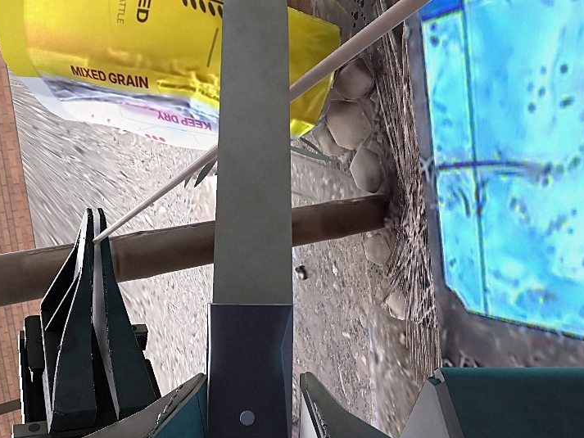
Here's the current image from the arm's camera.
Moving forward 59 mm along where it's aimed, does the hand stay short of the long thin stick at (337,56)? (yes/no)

No

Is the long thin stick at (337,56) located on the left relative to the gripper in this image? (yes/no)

No

